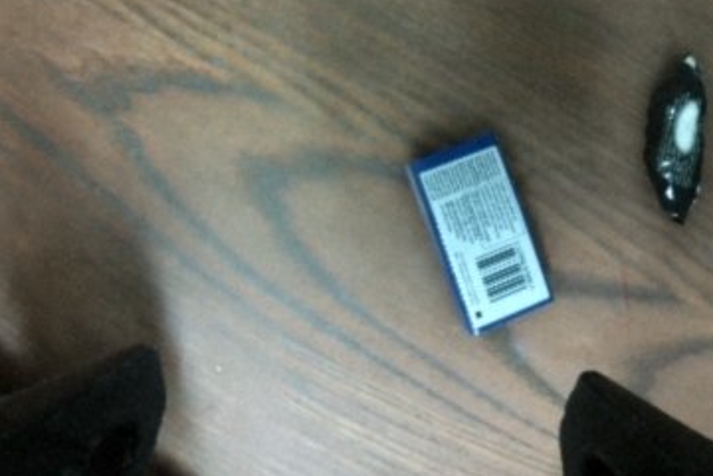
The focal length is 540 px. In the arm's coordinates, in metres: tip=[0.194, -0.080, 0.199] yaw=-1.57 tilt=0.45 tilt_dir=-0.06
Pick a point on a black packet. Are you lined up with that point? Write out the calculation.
Black packet: at (672, 163)
Going straight down, the gripper lands at: (359, 291)
Offset right in the image ≈ 0.143 m
Offset up in the image ≈ 0.065 m
Image right, in the arm's axes = (cos(yaw), sin(yaw)) = (cos(-1.57), sin(-1.57)) = (0.001, -1.000)
Image up, in the arm's axes = (-sin(yaw), cos(yaw)) = (1.000, 0.001)
Move = offset right · image right + offset up · image up = 0.143 · (0.001, -1.000) + 0.065 · (1.000, 0.001) = (0.065, -0.143) m
New position = tip + move = (0.194, -0.080) + (0.065, -0.143) = (0.259, -0.223) m
Length of the move = √(0.065² + (-0.143)²) = 0.157 m
Lined up (within 0.02 m)? 0.157 ≥ 0.02, so no
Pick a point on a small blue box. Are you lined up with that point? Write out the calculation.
Small blue box: at (470, 217)
Going straight down, the gripper lands at: (359, 291)
Offset right in the image ≈ 0.042 m
Offset up in the image ≈ 0.035 m
Image right, in the arm's axes = (cos(yaw), sin(yaw)) = (cos(-1.57), sin(-1.57)) = (0.001, -1.000)
Image up, in the arm's axes = (-sin(yaw), cos(yaw)) = (1.000, 0.001)
Move = offset right · image right + offset up · image up = 0.042 · (0.001, -1.000) + 0.035 · (1.000, 0.001) = (0.035, -0.042) m
New position = tip + move = (0.194, -0.080) + (0.035, -0.042) = (0.229, -0.122) m
Length of the move = √(0.035² + (-0.042)²) = 0.055 m
Lined up (within 0.02 m)? 0.055 ≥ 0.02, so no
